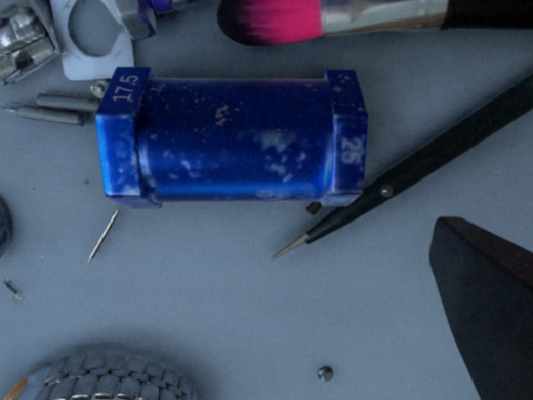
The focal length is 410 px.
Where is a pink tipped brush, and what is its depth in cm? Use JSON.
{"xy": [437, 9], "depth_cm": 12.5}
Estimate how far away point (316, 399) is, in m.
0.181
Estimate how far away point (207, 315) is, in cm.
16.8
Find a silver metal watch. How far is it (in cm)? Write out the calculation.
Location: (84, 387)
Endpoints: (15, 385), (190, 385)
Span in the image = 190 - 15 = 175 px
Physical span ≈ 6.8 cm
Distance = focal length · physical span / span in the image = 410 · 6.8 / 175 = 15.9 cm
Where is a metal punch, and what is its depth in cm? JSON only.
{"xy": [94, 104], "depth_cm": 13.9}
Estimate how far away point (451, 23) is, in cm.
12.9
